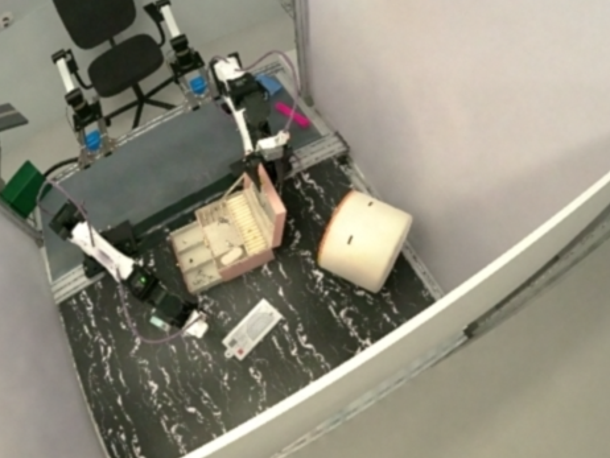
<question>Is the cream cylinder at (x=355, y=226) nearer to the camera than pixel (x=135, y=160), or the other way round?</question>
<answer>cream cylinder at (x=355, y=226)</answer>
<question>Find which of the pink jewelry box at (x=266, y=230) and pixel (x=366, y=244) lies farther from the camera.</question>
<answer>pink jewelry box at (x=266, y=230)</answer>
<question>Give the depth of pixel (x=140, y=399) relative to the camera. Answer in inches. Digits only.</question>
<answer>42.3</answer>
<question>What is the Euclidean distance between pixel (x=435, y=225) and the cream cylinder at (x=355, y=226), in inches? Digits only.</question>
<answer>9.4</answer>
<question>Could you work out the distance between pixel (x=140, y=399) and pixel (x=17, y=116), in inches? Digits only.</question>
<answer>44.7</answer>
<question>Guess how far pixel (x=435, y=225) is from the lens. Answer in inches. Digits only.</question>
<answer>42.0</answer>
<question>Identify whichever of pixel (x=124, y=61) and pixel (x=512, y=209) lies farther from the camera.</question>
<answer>pixel (x=124, y=61)</answer>
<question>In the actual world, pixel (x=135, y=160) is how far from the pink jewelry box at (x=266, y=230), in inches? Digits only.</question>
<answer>26.4</answer>
